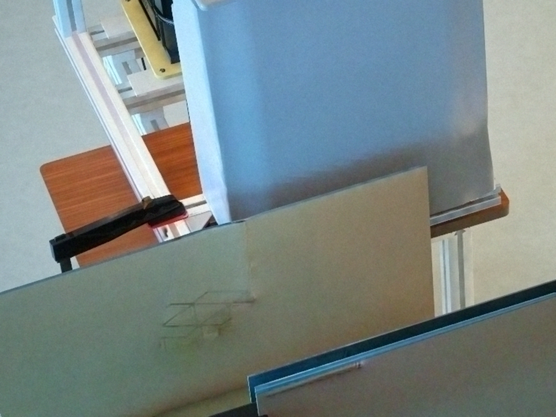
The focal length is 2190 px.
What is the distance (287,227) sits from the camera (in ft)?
9.59

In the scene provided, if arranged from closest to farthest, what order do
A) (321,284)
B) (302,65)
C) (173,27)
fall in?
(302,65)
(321,284)
(173,27)

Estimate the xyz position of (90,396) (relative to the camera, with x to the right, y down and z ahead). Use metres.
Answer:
(-0.256, 0.257, 3.000)

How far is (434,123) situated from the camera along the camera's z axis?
9.676 feet

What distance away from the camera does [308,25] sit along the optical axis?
9.112 ft

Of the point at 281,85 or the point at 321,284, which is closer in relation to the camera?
the point at 281,85

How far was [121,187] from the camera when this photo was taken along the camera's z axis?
10.492 ft

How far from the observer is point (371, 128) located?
2.92 metres

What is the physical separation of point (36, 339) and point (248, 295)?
29.6cm

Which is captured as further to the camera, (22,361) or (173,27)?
(173,27)

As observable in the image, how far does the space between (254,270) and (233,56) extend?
1.082 ft

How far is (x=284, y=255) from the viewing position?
9.694 ft

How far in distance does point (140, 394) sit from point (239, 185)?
1.121 feet

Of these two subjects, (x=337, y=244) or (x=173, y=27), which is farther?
(x=173, y=27)

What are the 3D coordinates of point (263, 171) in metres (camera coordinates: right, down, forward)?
(-0.020, -0.048, 2.900)

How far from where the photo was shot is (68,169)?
3239mm

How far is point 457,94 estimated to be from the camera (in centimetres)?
293.4

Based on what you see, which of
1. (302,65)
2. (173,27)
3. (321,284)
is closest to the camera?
(302,65)

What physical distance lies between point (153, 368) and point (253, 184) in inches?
11.83

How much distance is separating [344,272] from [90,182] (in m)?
0.44

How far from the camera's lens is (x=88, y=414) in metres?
3.02

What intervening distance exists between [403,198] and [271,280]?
0.693 feet

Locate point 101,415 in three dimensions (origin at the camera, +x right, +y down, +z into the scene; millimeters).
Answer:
(-243, 286, 3031)
